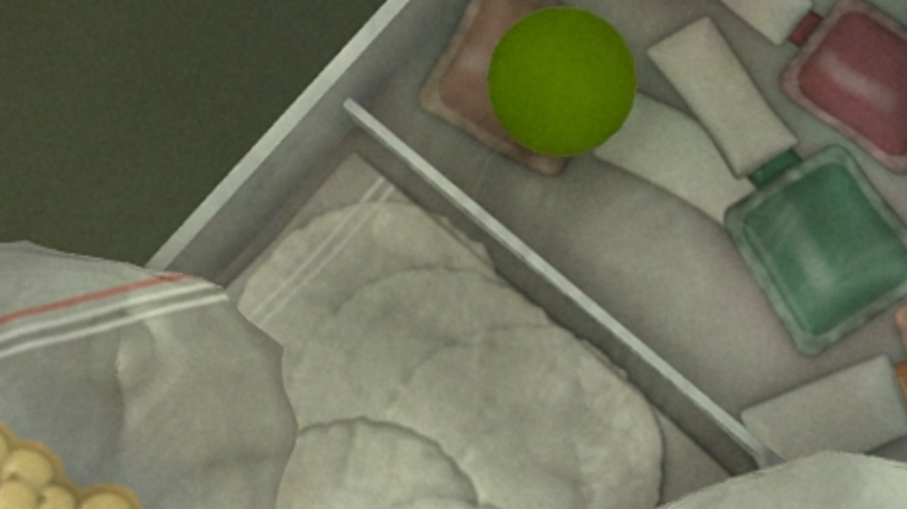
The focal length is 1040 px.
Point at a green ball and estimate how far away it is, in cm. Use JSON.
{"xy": [542, 89], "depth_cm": 16.6}
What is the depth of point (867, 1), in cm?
21.3
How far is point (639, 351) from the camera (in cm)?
17.8
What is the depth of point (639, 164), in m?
0.186
